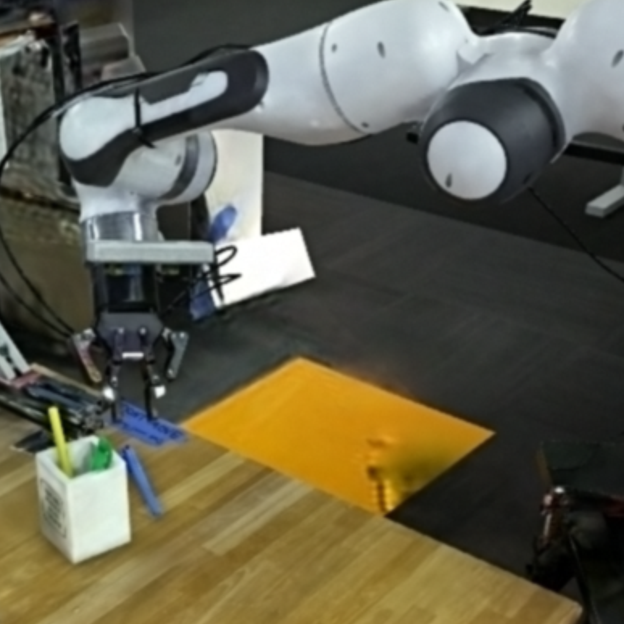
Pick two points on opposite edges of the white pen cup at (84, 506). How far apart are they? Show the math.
Actual span ≈ 12.0 cm
Endpoints: (79, 438), (88, 557)
Apparent span = √((88 − 79)² + (557 − 438)²) = 119 px
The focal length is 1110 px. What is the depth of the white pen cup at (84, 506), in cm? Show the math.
Depth = focal length × actual span ÷ apparent span = 1110 × 12.0 ÷ 119 = 111.9 cm
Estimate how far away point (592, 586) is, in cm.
106.9
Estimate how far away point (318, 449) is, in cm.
273.1
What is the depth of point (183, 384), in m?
3.02
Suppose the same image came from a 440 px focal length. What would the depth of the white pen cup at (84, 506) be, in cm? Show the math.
Depth = focal length × actual span ÷ apparent span = 440 × 12.0 ÷ 119 = 44.4 cm
